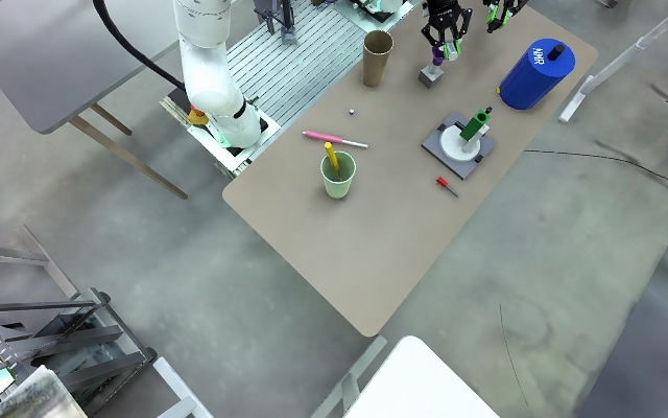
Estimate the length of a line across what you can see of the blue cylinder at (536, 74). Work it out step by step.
Actual size ≈ 13.1 cm
Edges: (520, 58), (551, 89)
Apparent size = √((551 − 520)² + (89 − 58)²) = 44 px
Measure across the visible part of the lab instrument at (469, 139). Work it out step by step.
Actual size ≈ 16.9 cm
Edges: (446, 118), (486, 154)
Apparent size = √((486 − 446)² + (154 − 118)²) = 54 px
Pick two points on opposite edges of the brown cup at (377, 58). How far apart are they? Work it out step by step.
Actual size ≈ 7.8 cm
Edges: (362, 57), (388, 59)
Apparent size = √((388 − 362)² + (59 − 57)²) = 26 px
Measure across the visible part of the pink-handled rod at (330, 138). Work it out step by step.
Actual size ≈ 20.9 cm
Edges: (302, 132), (367, 146)
Apparent size = √((367 − 302)² + (146 − 132)²) = 66 px
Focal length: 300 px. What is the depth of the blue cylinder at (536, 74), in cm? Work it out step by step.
Distance = focal length × actual size ÷ apparent size = 300 × 13.1 ÷ 44 = 89.3 cm
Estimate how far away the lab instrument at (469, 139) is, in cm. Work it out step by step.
Distance = focal length × actual size ÷ apparent size = 300 × 16.9 ÷ 54 = 93.9 cm
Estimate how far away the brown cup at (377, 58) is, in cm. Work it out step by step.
Distance = focal length × actual size ÷ apparent size = 300 × 7.8 ÷ 26 = 90.0 cm
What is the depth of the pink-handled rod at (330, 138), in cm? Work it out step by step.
Distance = focal length × actual size ÷ apparent size = 300 × 20.9 ÷ 66 = 95.0 cm
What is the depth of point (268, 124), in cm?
116.0
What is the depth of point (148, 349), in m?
1.57
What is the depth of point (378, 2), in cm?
121.4
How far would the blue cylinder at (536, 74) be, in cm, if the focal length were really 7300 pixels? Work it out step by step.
Distance = focal length × actual size ÷ apparent size = 7300 × 13.1 ÷ 44 = 2173.4 cm
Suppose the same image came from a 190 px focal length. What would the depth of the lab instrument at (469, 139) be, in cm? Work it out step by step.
Distance = focal length × actual size ÷ apparent size = 190 × 16.9 ÷ 54 = 59.5 cm
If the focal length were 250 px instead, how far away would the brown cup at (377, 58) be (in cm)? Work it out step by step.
Distance = focal length × actual size ÷ apparent size = 250 × 7.8 ÷ 26 = 75.0 cm
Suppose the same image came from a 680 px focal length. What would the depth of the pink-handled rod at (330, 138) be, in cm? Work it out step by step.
Distance = focal length × actual size ÷ apparent size = 680 × 20.9 ÷ 66 = 215.3 cm
